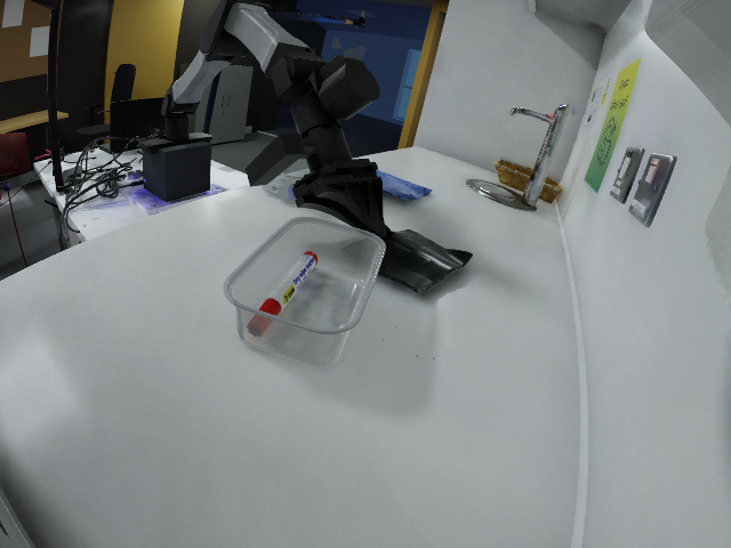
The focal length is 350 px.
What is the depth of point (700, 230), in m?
0.18
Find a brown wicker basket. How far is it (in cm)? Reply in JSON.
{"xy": [514, 179], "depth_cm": 103.0}
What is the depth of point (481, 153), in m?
1.18
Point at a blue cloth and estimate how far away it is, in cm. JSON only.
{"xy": [400, 186], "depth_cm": 71.8}
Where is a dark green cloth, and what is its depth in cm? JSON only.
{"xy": [401, 260], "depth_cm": 43.1}
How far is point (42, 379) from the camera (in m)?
0.17
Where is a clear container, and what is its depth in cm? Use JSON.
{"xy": [328, 317], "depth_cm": 32.0}
